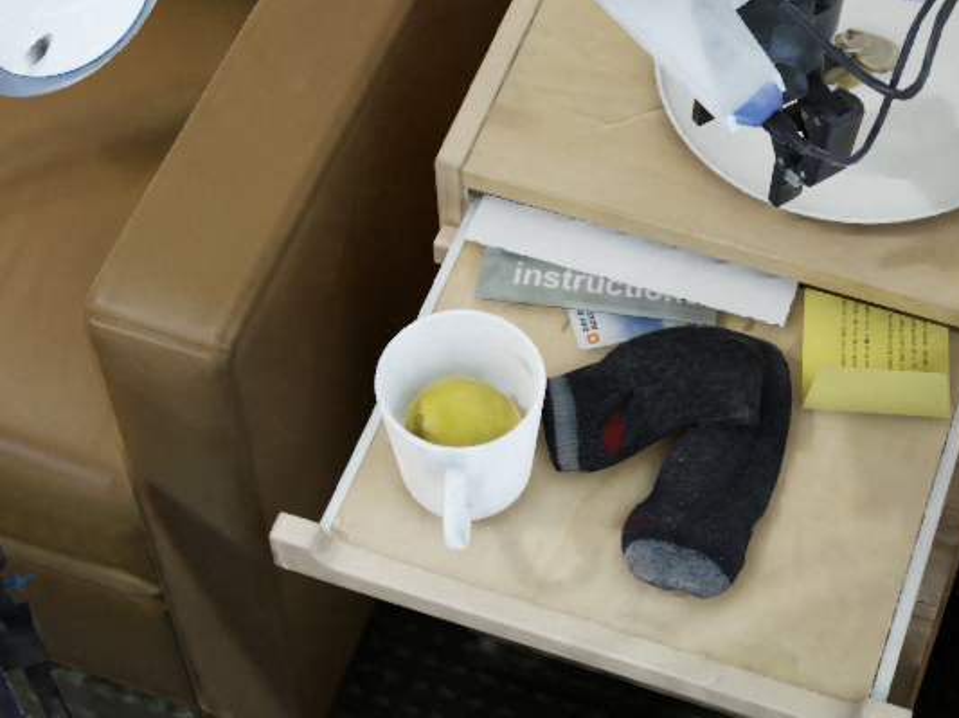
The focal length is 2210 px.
The real-world width of the yellow paper note is close to 0.09 m.
Relative to the camera, the white mug sits at a depth of 1.22 m.
